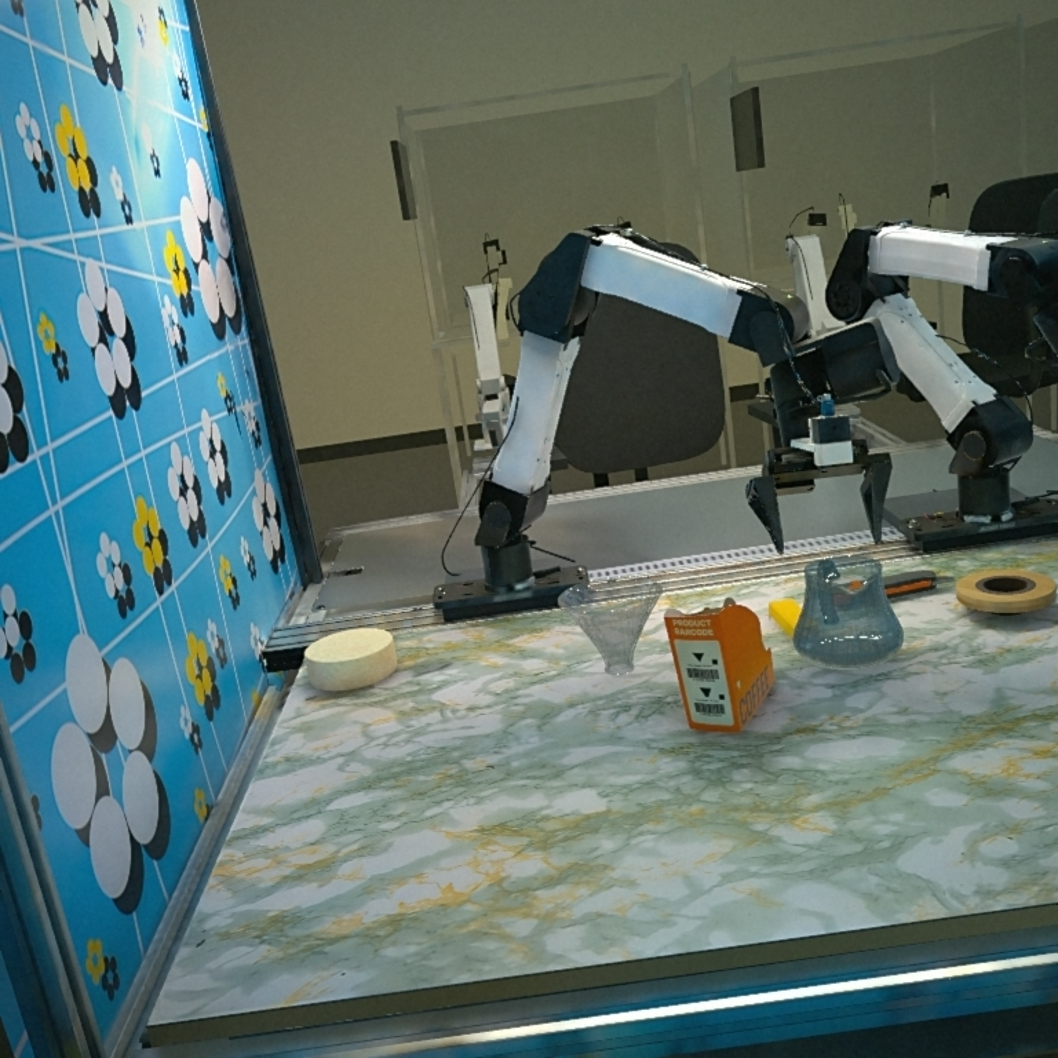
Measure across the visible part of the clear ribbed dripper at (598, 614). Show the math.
Physical size ≈ 9.3 cm
Opposite edges: (558, 600), (641, 631)
Apparent size = √((641 - 558)² + (631 - 600)²) = 89 px
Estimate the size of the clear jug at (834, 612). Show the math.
Physical size ≈ 9.1 cm
Opposite edges: (800, 612), (894, 612)
Apparent size = 894 - 800 = 94 px
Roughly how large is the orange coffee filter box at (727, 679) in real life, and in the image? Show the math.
Physical size ≈ 11.5 cm
Opposite edges: (712, 613), (740, 732)
Apparent size = √((740 - 712)² + (732 - 613)²) = 122 px
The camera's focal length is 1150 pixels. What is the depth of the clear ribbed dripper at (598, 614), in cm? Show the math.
Distance from the camera = focal length × physical size / apparent size = 1150 × 9.3 / 89 = 120.2 cm
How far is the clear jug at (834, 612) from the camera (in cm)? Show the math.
Distance from the camera = focal length × physical size / apparent size = 1150 × 9.1 / 94 = 111.3 cm
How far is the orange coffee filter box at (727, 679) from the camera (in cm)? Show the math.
Distance from the camera = focal length × physical size / apparent size = 1150 × 11.5 / 122 = 108.4 cm
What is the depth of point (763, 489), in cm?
116.4
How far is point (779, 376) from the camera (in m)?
1.218
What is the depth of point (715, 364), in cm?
295.1
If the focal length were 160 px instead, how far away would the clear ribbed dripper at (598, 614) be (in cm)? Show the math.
Distance from the camera = focal length × physical size / apparent size = 160 × 9.3 / 89 = 16.7 cm
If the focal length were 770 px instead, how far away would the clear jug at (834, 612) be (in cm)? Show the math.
Distance from the camera = focal length × physical size / apparent size = 770 × 9.1 / 94 = 74.5 cm
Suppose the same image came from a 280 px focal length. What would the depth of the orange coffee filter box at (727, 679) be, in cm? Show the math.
Distance from the camera = focal length × physical size / apparent size = 280 × 11.5 / 122 = 26.4 cm
